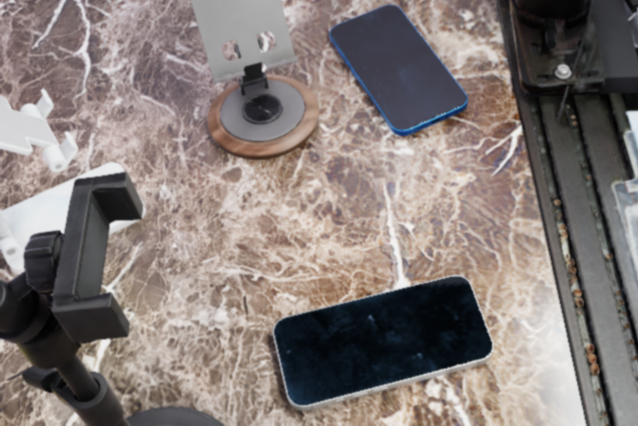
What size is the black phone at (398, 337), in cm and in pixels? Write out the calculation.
True size ≈ 14.7 cm
Endpoints: (280, 367), (483, 316)
Apparent size = √((483 − 280)² + (367 − 316)²) = 209 px
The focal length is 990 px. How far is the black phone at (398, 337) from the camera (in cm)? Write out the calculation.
Depth = focal length × true size / apparent size = 990 × 14.7 / 209 = 69.6 cm
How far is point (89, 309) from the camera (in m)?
0.404
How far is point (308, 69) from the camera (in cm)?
88.7
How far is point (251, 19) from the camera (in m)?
0.785
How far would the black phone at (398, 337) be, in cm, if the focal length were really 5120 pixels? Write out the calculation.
Depth = focal length × true size / apparent size = 5120 × 14.7 / 209 = 360.1 cm
